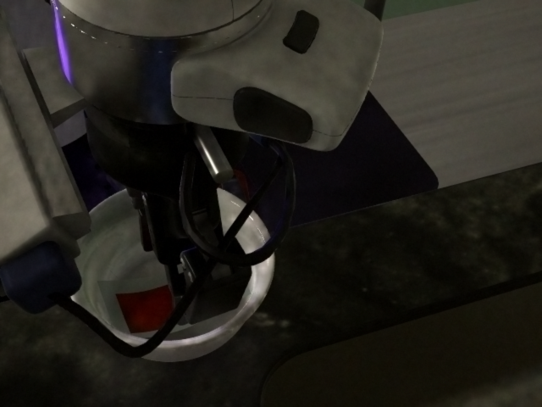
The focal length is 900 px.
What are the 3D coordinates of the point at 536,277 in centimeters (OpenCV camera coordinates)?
(17.0, 4.8, 57.5)

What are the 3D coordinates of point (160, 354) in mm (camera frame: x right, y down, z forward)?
(-61, 83, 491)

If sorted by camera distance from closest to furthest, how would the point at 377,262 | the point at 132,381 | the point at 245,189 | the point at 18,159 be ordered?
the point at 18,159 → the point at 132,381 → the point at 377,262 → the point at 245,189

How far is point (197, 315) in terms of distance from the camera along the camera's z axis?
1.436 feet

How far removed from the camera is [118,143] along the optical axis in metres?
0.377

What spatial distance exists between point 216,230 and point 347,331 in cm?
13.3

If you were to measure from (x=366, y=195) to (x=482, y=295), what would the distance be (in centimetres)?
21.6

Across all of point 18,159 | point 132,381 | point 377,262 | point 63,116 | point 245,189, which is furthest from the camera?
point 245,189

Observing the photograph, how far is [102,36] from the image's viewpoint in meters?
0.321

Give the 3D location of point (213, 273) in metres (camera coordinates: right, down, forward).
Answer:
(-0.026, 0.032, 0.406)

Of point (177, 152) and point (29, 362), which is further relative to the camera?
point (29, 362)

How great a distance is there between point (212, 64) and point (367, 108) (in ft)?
1.716

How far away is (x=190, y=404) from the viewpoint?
0.505 m

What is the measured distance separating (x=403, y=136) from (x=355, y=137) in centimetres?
4.4

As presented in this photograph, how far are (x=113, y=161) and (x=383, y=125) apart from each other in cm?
46.7

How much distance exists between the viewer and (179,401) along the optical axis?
506mm

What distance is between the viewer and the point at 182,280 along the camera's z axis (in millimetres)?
462

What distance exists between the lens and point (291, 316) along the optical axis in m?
0.545

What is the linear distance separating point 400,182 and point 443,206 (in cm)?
17.1

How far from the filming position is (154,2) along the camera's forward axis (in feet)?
1.009

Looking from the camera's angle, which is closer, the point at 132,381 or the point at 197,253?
the point at 197,253

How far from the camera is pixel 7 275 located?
313mm

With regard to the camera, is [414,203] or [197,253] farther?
[414,203]
